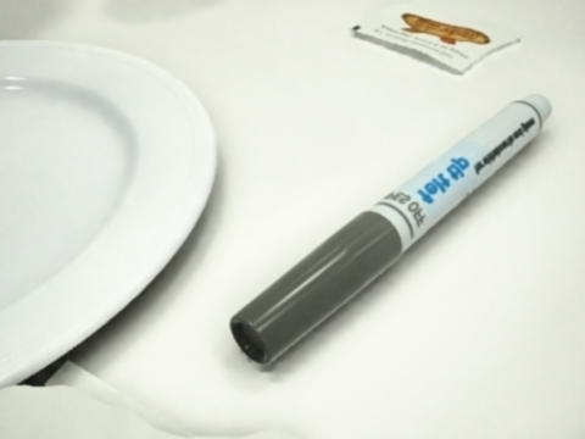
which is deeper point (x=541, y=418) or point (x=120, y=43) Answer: point (x=120, y=43)
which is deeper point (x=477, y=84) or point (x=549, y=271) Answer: point (x=477, y=84)
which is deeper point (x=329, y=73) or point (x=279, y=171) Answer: point (x=329, y=73)
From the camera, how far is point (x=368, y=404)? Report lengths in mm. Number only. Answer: 120
